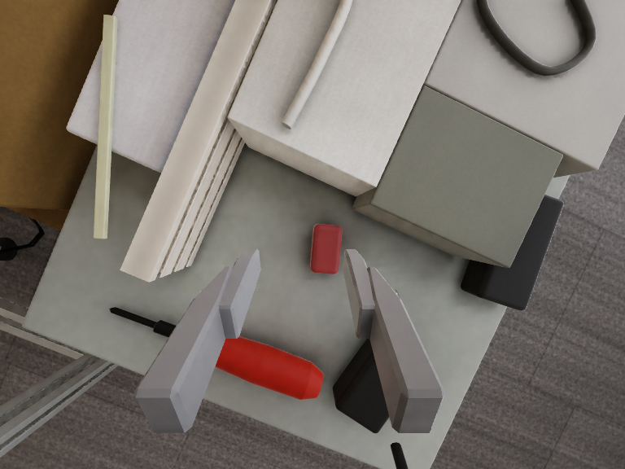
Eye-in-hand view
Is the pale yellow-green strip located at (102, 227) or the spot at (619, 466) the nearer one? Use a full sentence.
Looking at the pale yellow-green strip located at (102, 227) and the spot at (619, 466), what sits nearer the lens is the pale yellow-green strip located at (102, 227).

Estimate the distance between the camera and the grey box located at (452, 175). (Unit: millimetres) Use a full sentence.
The z-distance from the camera to the grey box located at (452, 175) is 185 mm.

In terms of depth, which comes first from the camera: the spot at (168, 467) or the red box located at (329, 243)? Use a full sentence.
Depth-wise, of the spot at (168, 467) and the red box located at (329, 243), the nearer is the red box located at (329, 243).

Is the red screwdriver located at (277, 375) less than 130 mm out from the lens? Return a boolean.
False

